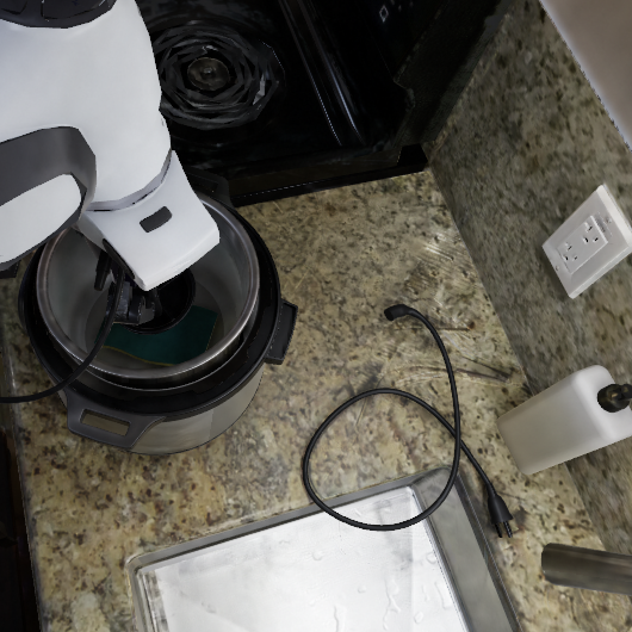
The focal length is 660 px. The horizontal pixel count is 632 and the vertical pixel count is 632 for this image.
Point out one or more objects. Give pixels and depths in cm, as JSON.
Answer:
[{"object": "black power cord", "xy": [499, 513], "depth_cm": 76.2}, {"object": "white soap bottle", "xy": [533, 437], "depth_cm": 75.8}]

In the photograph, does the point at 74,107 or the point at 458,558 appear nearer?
the point at 74,107

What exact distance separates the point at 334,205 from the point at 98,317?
0.37 meters

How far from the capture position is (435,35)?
2.337ft

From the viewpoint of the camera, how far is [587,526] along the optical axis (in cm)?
79.8

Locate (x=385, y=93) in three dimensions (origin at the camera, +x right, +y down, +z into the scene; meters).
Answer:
(0.090, -0.291, 0.868)

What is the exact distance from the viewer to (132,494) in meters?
0.71

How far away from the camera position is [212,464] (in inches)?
29.16

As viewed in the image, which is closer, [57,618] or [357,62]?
[57,618]

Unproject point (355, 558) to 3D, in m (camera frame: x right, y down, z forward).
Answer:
(0.050, 0.314, 0.880)

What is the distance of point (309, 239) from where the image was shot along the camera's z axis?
881 mm

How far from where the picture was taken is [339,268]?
0.87 metres

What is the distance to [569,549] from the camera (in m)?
0.52

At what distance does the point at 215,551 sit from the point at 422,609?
27.5 cm

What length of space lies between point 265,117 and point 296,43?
0.419 feet

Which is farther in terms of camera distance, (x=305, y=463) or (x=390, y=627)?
(x=390, y=627)

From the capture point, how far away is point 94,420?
0.60 metres
